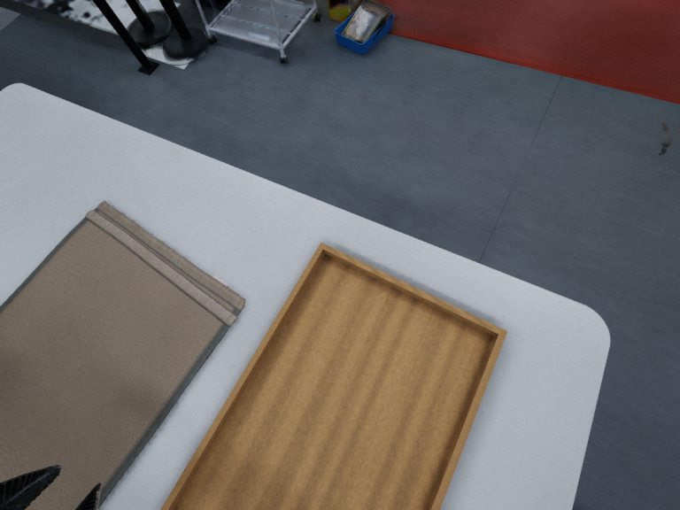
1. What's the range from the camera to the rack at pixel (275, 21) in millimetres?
1578 mm
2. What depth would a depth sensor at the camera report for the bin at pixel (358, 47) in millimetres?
1691 mm
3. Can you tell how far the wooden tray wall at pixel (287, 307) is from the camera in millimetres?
408 mm
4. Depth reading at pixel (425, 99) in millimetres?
1566 mm
